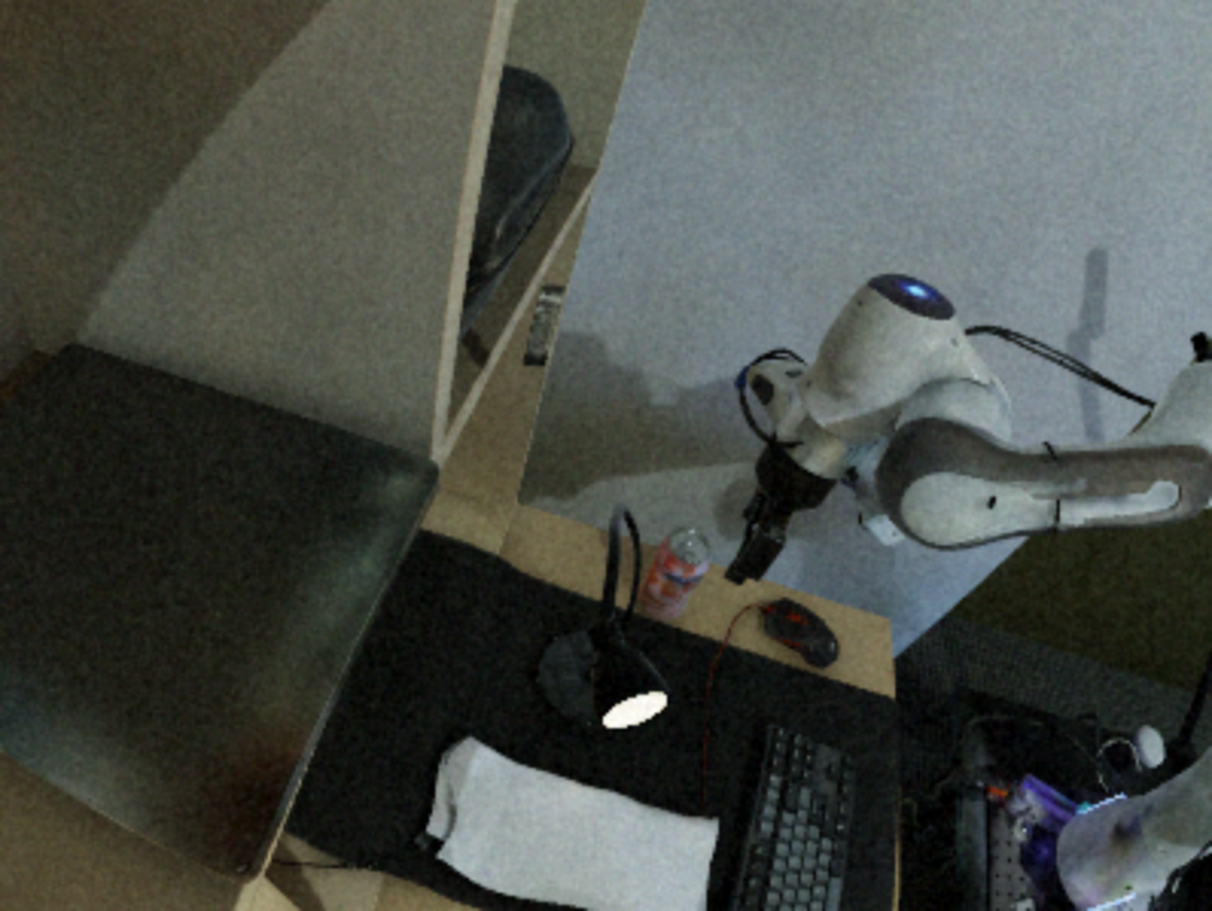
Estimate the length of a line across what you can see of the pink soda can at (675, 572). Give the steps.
Real size ~ 12.3 cm
Edges: (653, 617), (697, 530)
Size in the image = sqrt((697 - 653)**2 + (617 - 530)**2) = 97 px
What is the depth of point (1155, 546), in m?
1.668
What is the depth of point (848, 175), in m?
0.850
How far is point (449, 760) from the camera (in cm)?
65.9
